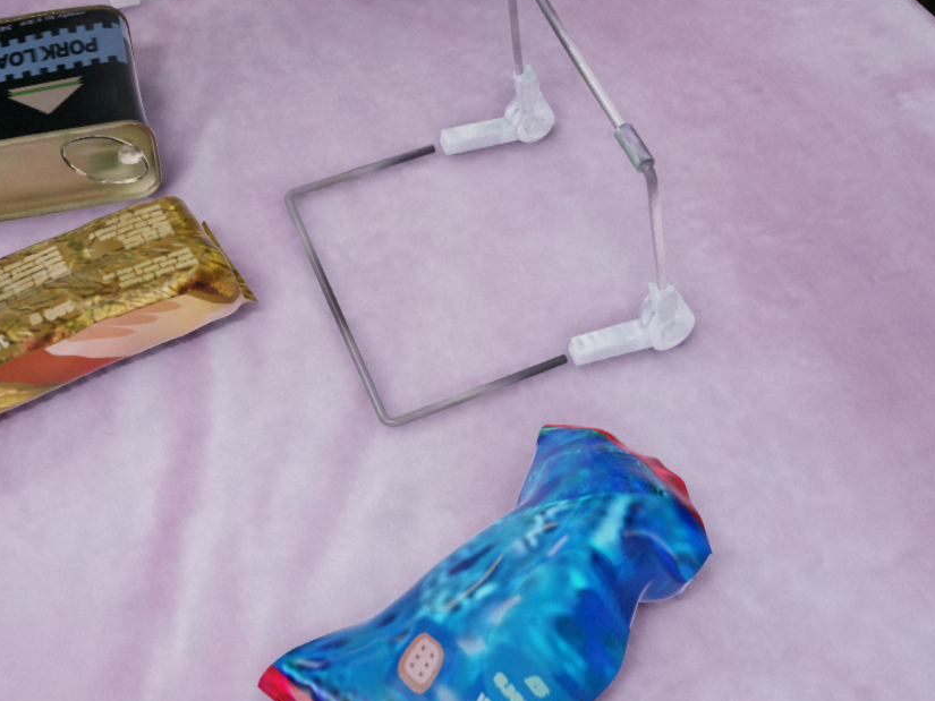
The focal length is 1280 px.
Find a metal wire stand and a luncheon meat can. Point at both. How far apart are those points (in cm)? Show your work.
Metal wire stand: pixel (666, 331), depth ~ 59.2 cm
Luncheon meat can: pixel (42, 147), depth ~ 60.1 cm
Offset in the image plane ~ 30.5 cm
Depth offset = 60.1 - 59.2 = 0.9 cm
Distance = sqrt(offset in the image plane**2 + depth offset**2) = sqrt(30.5**2 + 0.9**2) = 30.5 cm
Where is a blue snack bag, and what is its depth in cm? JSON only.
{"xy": [503, 650], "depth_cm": 46.4}
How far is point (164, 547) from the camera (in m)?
0.535
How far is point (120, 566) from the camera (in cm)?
52.9
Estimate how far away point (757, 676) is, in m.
0.517
